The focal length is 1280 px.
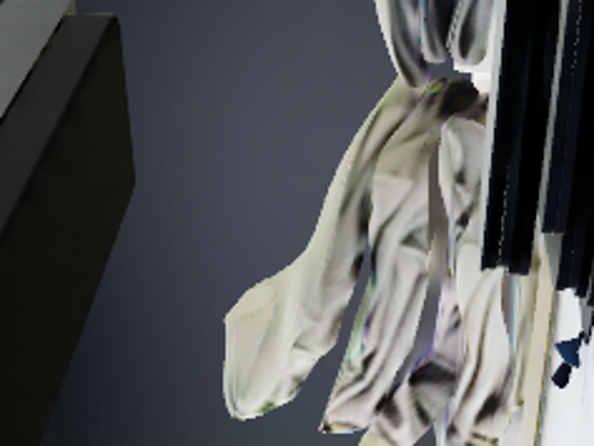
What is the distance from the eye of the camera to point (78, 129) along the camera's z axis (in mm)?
71

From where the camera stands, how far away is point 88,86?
0.242 ft

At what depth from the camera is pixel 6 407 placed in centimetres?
5.9

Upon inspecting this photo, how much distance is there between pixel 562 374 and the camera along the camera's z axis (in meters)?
0.757

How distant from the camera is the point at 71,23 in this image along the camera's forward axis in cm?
8.0

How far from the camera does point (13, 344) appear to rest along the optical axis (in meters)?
0.060
